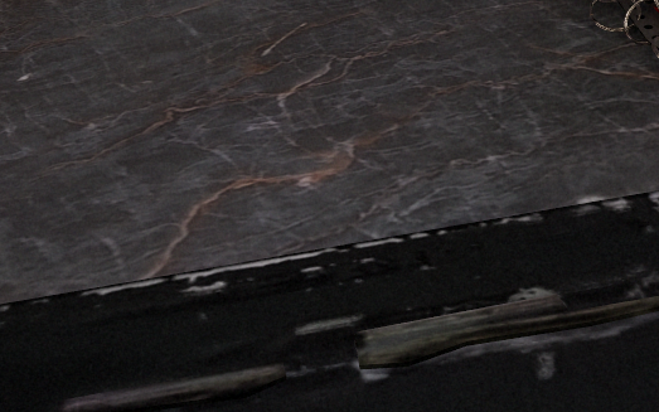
the depth at the spot at <465, 408>?

Approx. 415 millimeters

Find the depth of the spot at <219, 297>.

Approx. 468 millimeters

What's the z-distance of the spot at <541, 228> from the camera?

Approx. 485 millimeters

The spot at <73, 154> — depth?

Approx. 556 millimeters

What's the depth to the spot at <305, 270>?

Approx. 477 millimeters

If you stretched a string from the spot at <465, 408> straight to the spot at <541, 228>, how long would it be?

Approx. 95 millimeters

If you measured from the camera, would the spot at <379, 286> or the spot at <148, 131> be closer?

The spot at <379, 286>

